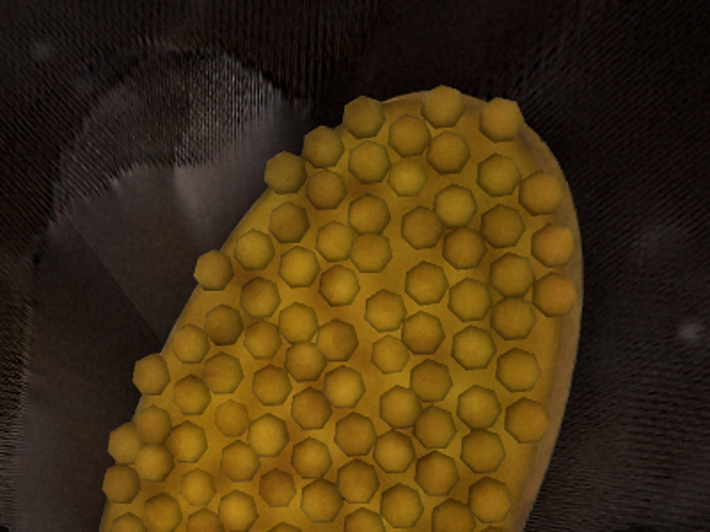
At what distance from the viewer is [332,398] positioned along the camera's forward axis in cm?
11.4

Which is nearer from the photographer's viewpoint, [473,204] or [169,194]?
[473,204]

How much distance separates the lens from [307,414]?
0.115 meters

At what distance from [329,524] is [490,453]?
27 mm

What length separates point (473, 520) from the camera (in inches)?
4.39

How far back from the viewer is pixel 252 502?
0.118 m

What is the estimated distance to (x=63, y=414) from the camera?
0.532 ft

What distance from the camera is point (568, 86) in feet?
0.444

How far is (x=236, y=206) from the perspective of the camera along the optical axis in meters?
0.154

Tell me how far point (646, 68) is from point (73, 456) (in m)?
0.135

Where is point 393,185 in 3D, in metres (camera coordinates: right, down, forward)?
(0.006, -0.012, 0.113)

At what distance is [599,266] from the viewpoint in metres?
0.139

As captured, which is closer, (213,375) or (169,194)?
(213,375)

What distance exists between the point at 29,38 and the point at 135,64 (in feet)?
0.071

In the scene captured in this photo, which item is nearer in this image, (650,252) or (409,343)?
(409,343)

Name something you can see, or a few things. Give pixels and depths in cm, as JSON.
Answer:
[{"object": "yellow scrub brush", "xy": [286, 417], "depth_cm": 11.7}]

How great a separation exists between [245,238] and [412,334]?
2.9 centimetres

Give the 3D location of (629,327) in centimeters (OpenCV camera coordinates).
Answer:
(4.9, 1.1, 13.8)
